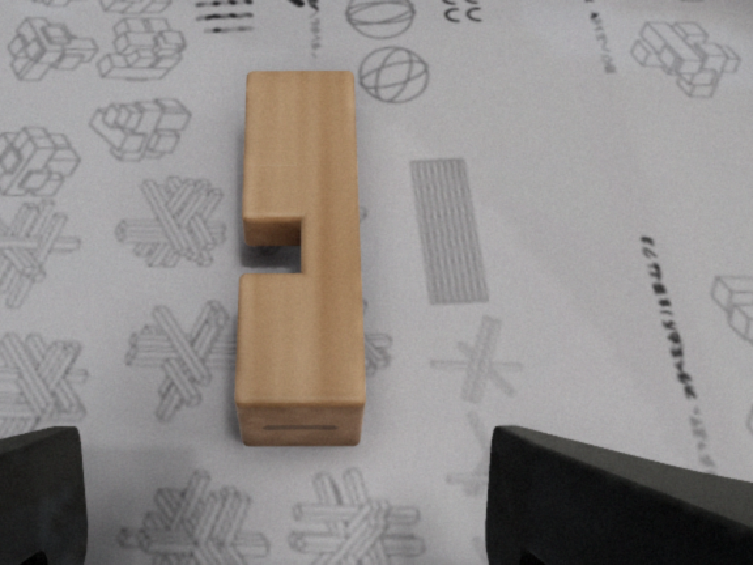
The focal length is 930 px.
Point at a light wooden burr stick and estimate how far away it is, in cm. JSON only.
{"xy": [285, 327], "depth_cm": 13.5}
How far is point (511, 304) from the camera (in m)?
0.158
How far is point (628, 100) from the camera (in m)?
0.179
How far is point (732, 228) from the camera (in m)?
0.165
